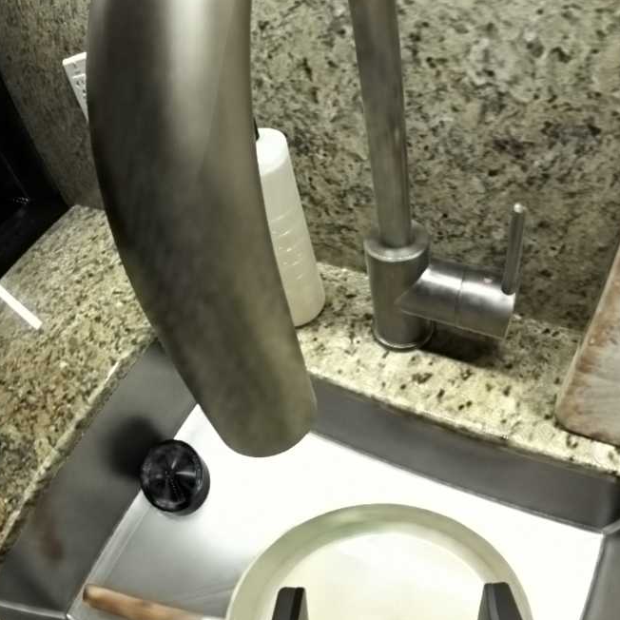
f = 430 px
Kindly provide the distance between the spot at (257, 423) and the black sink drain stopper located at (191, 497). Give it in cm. 43.7 centimeters.
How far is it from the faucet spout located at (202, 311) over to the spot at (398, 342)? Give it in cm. 31.2 centimeters.
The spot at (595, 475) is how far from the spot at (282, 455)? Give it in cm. 34.2 centimeters.
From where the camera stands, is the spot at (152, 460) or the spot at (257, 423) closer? The spot at (257, 423).
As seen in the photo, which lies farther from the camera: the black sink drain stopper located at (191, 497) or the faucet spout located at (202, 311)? The black sink drain stopper.
